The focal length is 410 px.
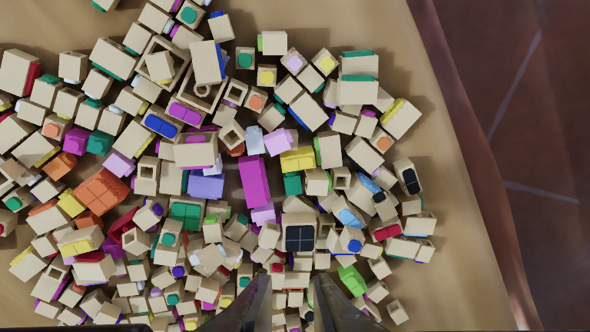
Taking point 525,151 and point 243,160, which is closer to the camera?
point 243,160

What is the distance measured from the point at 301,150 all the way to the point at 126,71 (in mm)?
82

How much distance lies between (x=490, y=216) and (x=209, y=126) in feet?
0.56

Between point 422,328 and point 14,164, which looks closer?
point 14,164

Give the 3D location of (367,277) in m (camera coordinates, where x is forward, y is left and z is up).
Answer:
(0.228, -0.041, -0.063)

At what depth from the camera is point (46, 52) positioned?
167mm

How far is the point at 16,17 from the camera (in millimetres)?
161

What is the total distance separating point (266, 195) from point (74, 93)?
9.5 centimetres

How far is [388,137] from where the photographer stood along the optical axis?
0.605 feet

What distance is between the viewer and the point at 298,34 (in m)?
0.17

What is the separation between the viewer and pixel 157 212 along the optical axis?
0.18 metres

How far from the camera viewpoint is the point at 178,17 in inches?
6.20

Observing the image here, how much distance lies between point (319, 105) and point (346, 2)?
0.04m

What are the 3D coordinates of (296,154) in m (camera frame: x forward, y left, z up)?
(0.185, -0.001, 0.005)

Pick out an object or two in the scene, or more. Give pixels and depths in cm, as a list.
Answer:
- orange brick (97, 200): 18.1 cm
- tan brick (220, 19): 16.0 cm
- beige brick (346, 91): 16.8 cm
- magenta brick (253, 162): 18.5 cm

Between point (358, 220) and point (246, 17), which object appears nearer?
point (246, 17)

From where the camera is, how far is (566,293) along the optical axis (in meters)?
0.91

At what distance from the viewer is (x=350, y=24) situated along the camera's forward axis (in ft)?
0.57
